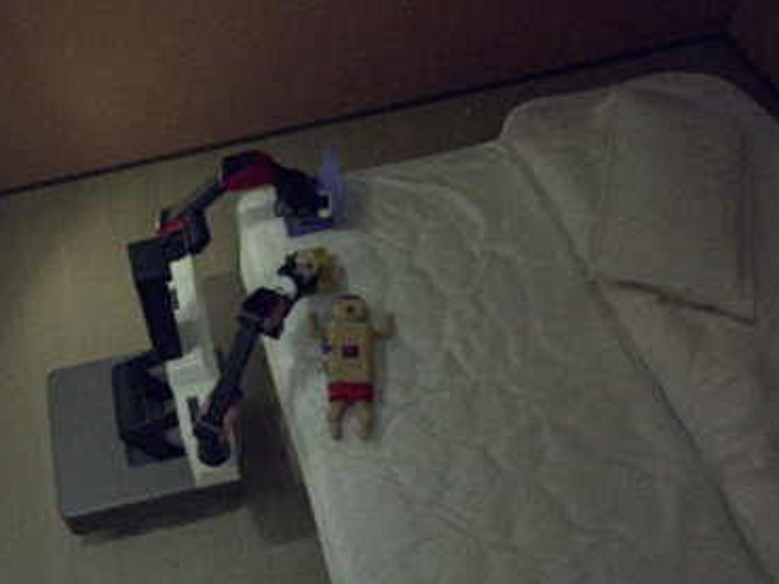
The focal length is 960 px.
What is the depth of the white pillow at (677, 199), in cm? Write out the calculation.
Physical size ≈ 42.7 cm
Opposite edges: (603, 190), (753, 210)
Size in the image = √((753 − 603)² + (210 − 190)²) = 151 px
Distance = focal length × physical size ÷ size in the image = 960 × 42.7 ÷ 151 = 271.5 cm
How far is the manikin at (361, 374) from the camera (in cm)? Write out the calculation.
Physical size ≈ 39.4 cm
Opposite edges: (346, 295), (371, 428)
Size in the image = √((371 − 346)² + (428 − 295)²) = 135 px
Distance = focal length × physical size ÷ size in the image = 960 × 39.4 ÷ 135 = 280.2 cm
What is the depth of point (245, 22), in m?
3.508
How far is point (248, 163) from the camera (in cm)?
255.4
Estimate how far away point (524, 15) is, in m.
3.835
